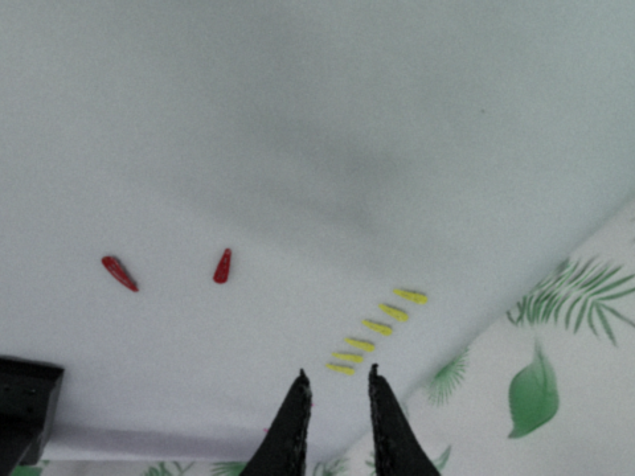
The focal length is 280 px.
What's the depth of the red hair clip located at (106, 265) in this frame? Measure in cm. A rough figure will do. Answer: 27 cm
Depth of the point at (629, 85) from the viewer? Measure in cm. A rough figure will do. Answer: 20 cm
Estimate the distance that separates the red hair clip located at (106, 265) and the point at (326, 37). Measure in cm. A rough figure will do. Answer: 26 cm
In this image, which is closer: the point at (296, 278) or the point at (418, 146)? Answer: The point at (418, 146)
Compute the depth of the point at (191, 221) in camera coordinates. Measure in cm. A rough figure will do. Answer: 25 cm
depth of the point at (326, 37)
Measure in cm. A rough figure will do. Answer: 18 cm
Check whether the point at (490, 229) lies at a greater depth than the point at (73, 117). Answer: Yep
